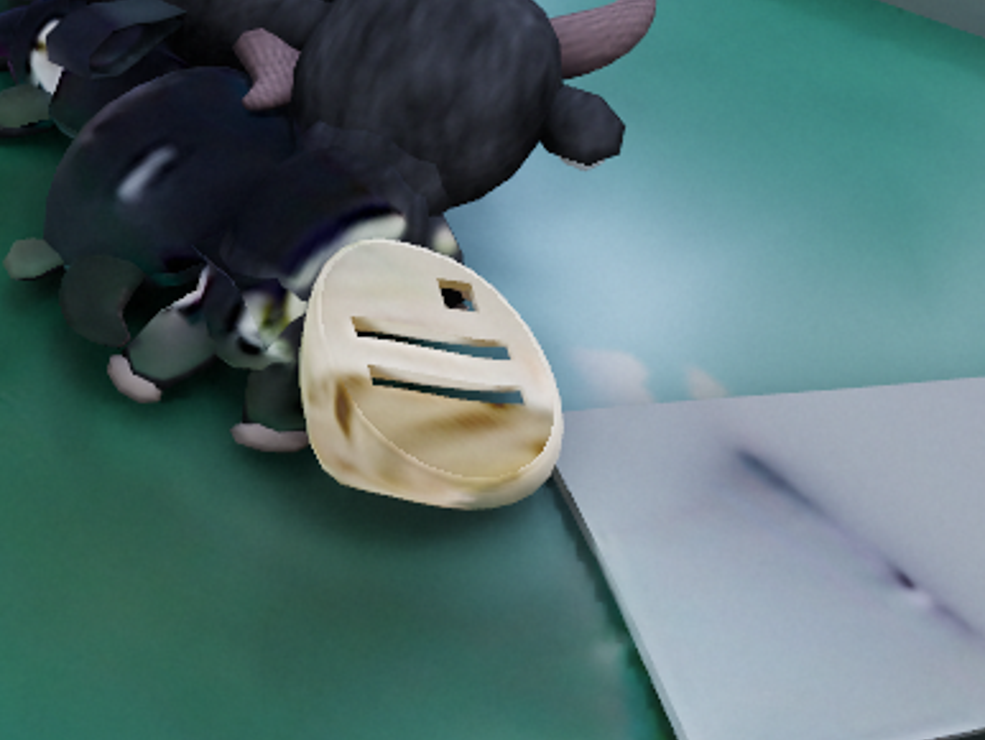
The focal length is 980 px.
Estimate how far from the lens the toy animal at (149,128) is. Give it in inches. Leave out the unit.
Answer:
9.1
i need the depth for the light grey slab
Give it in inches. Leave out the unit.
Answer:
7.7
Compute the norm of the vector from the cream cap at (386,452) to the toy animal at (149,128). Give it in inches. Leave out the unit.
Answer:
4.1
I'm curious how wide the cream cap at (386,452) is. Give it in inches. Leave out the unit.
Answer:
2.3
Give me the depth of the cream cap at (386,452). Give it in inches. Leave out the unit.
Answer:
7.4
